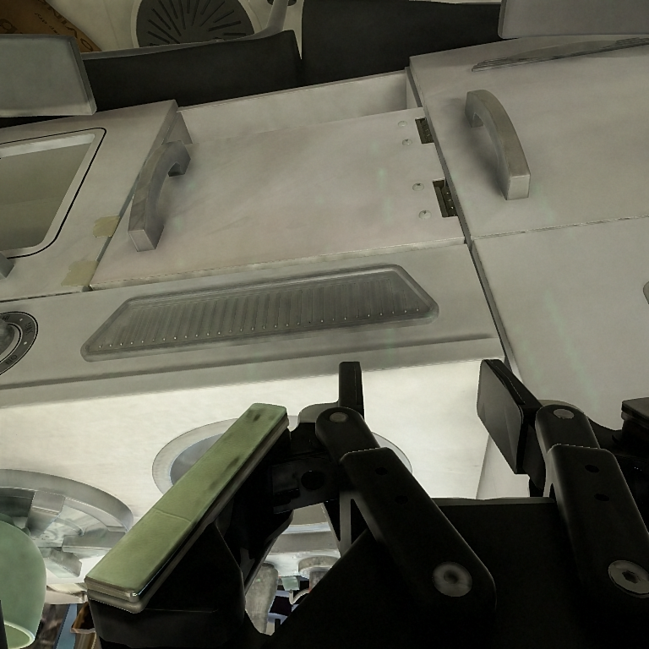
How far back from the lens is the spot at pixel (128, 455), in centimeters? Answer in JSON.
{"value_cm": 27.8}
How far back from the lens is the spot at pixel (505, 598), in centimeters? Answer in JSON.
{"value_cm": 7.3}
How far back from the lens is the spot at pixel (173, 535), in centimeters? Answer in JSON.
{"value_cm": 8.0}
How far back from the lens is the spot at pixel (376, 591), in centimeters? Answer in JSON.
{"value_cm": 7.5}
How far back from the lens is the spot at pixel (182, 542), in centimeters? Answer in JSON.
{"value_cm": 7.9}
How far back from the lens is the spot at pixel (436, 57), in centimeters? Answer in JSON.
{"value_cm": 46.2}
